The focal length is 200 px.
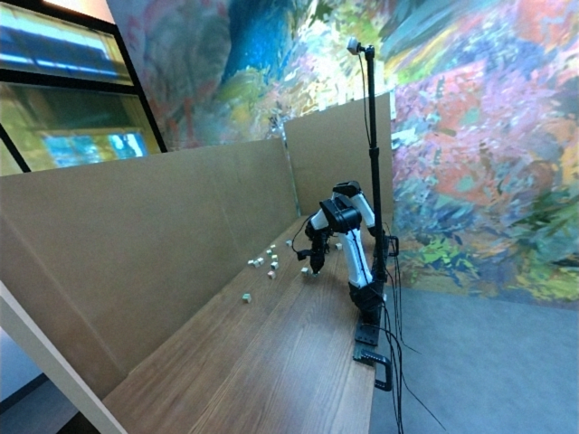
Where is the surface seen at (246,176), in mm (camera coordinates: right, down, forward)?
(-282, -264, 1288)

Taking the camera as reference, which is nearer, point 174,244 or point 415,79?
point 174,244

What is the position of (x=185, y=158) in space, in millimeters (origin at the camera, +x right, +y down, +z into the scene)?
(-497, -277, 935)

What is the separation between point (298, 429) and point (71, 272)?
829 millimetres

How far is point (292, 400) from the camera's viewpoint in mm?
548

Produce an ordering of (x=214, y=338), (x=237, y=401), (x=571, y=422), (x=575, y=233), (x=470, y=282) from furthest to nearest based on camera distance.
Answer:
(x=470, y=282), (x=575, y=233), (x=571, y=422), (x=214, y=338), (x=237, y=401)

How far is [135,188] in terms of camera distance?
775mm

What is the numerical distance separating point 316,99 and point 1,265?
67.56 inches

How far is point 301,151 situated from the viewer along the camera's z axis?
1686 millimetres

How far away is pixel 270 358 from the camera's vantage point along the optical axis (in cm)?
67.2

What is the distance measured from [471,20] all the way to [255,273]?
5.846 ft

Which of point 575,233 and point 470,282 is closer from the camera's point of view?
point 575,233

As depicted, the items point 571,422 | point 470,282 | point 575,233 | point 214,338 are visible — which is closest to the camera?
point 214,338

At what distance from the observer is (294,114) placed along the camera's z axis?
1609mm

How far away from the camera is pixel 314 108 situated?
4.995 feet

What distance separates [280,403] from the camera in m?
0.547

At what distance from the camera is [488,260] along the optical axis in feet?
4.585

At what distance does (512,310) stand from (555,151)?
1066 mm

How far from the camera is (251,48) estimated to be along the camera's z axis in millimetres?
1561

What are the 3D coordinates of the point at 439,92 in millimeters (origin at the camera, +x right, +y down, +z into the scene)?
(897, -745, 1177)

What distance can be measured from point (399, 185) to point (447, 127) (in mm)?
435

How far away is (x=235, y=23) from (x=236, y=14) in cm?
5.8

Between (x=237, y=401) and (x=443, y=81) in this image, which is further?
(x=443, y=81)
